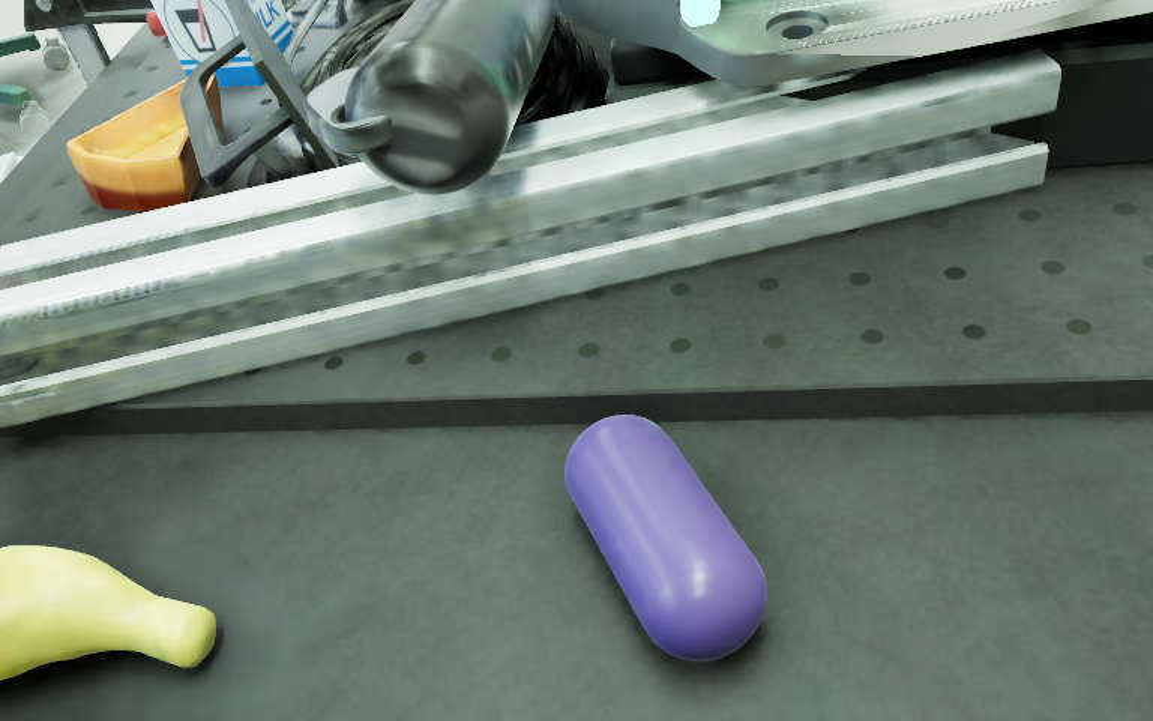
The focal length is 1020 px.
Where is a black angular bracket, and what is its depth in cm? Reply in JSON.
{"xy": [204, 129], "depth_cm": 36.8}
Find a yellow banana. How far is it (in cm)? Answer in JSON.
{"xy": [101, 604], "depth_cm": 24.1}
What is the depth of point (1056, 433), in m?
0.258
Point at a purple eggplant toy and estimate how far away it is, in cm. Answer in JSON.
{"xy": [679, 567], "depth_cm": 21.2}
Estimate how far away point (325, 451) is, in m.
0.298
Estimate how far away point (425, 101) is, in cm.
24.6
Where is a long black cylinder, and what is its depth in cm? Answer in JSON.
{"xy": [422, 77], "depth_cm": 24.5}
